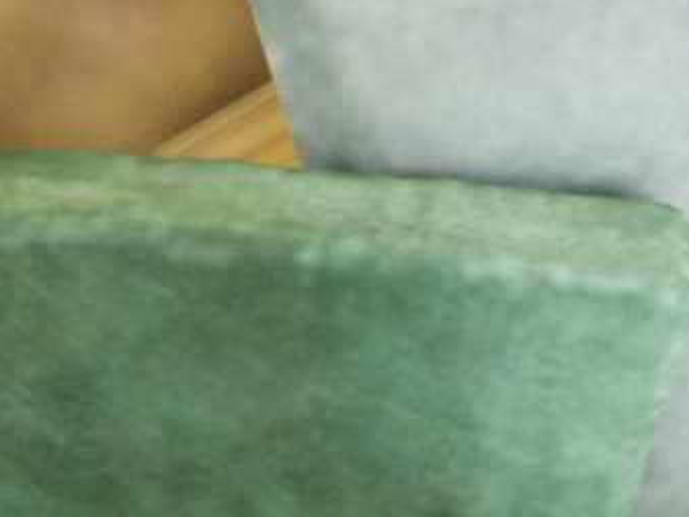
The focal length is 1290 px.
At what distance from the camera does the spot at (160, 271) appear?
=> Around 9.3 cm.
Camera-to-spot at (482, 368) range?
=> Around 9.5 cm.
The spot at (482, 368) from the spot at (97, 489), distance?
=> Around 3.4 cm.
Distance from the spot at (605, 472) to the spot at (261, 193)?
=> Around 3.4 cm.
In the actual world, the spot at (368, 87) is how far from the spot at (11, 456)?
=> Around 4.1 cm.
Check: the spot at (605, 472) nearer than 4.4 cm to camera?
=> No.
